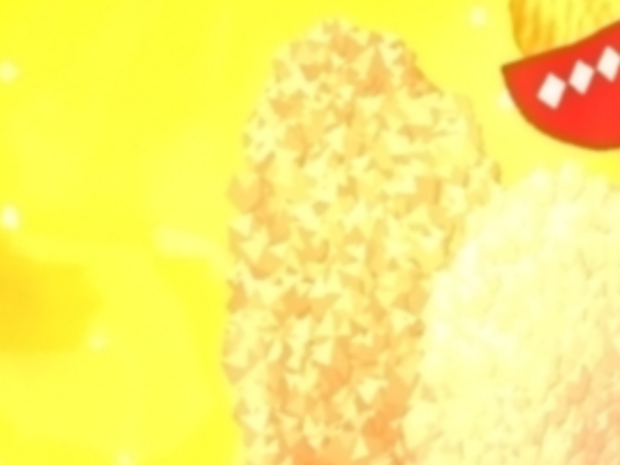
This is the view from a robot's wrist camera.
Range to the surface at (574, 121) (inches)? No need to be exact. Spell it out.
Eight inches
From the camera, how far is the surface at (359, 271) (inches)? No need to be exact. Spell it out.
Eight inches
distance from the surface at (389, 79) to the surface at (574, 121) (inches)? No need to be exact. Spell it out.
One inch
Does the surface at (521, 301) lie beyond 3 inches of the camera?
Yes
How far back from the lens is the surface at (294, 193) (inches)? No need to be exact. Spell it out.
Eight inches
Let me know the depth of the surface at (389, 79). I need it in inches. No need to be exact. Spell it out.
Eight inches
